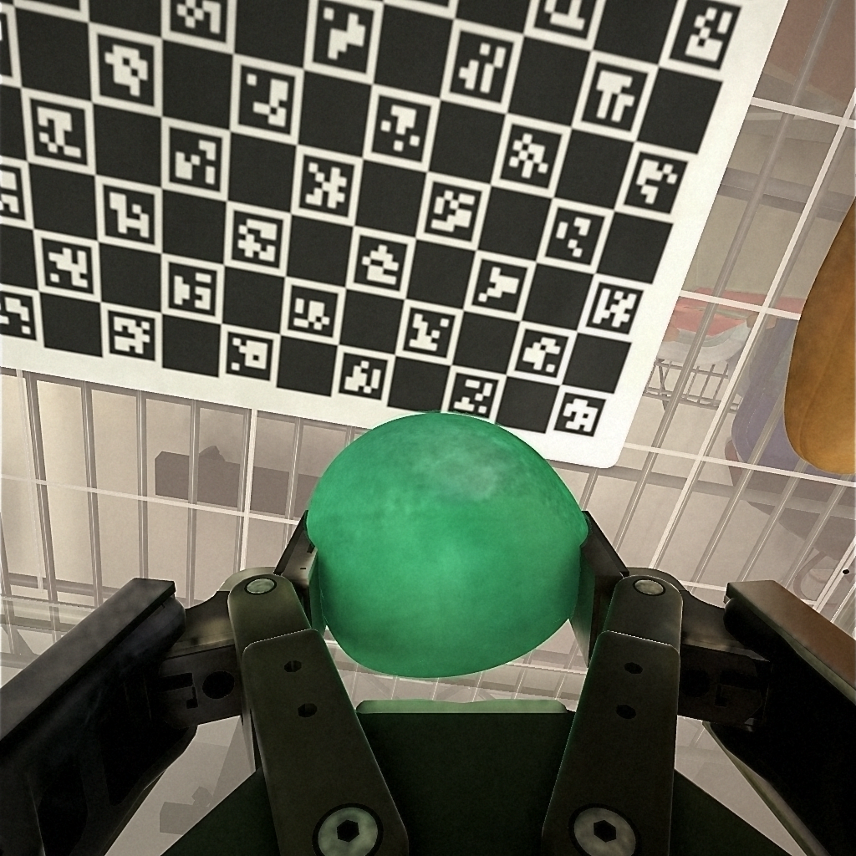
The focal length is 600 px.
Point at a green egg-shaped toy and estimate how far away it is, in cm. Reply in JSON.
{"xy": [450, 536], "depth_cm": 11.7}
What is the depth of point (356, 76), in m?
0.173
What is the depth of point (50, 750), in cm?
7.9
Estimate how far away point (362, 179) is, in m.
0.185
